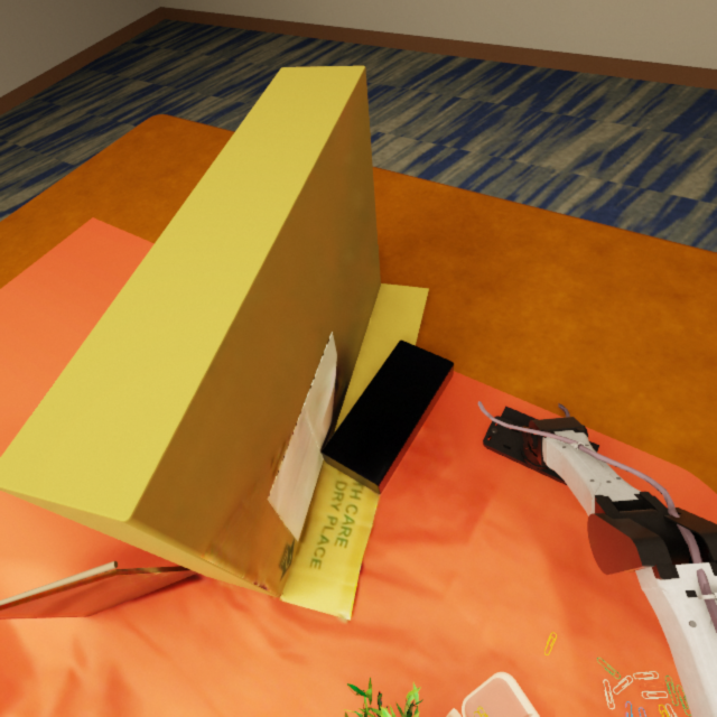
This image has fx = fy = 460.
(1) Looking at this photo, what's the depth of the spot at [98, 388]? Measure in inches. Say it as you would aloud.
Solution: Seventeen inches
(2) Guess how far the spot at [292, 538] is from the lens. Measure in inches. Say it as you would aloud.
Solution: Thirty-one inches
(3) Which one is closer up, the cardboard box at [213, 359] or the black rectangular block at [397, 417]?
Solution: The cardboard box
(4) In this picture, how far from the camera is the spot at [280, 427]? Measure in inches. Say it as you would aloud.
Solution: Twenty-five inches
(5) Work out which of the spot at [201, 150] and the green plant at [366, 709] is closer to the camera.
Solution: The green plant at [366, 709]
